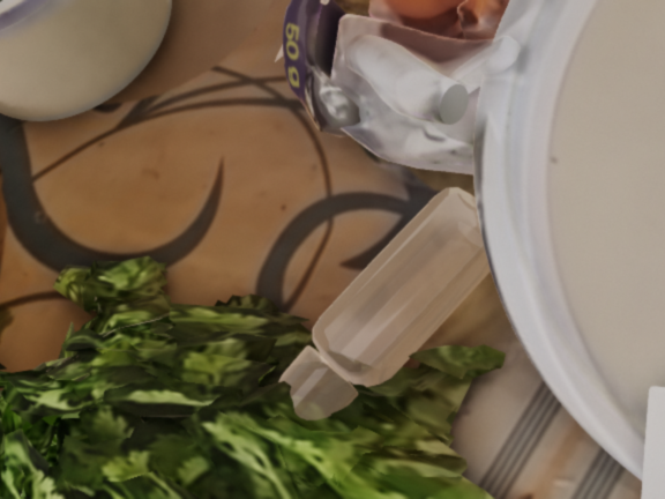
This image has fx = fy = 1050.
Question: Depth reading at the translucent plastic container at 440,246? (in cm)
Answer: 42.9 centimeters

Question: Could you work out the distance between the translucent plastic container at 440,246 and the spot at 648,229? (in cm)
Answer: 8.0 centimeters

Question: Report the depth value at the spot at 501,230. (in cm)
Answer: 42.2 centimeters

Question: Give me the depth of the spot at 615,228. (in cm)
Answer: 40.5 centimeters

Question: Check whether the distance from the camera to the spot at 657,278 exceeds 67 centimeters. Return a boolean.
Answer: false

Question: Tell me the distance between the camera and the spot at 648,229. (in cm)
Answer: 39.9 centimeters

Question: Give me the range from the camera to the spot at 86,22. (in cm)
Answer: 48.6 centimeters

